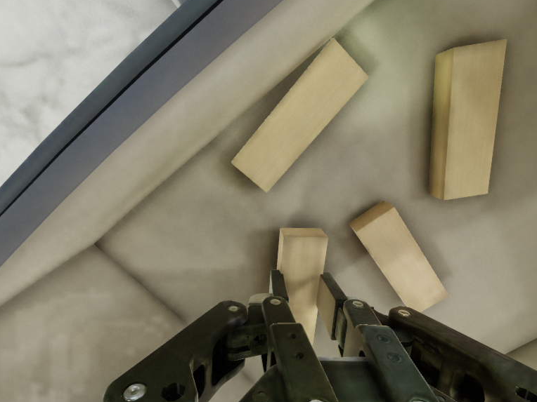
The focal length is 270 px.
**Question:** Give the true size of the wooden block seen at (273, 156) along its longest axis. (Unit: inches)
**Answer:** 3.0 inches

**Question:** The wooden block seen at (273, 156) — how wide is it in reality? (Unit: inches)
**Answer:** 1.0 inches

**Question:** How far does the camera sit from the wooden block seen at (273, 156)? (Unit: inches)
**Answer:** 5.6 inches

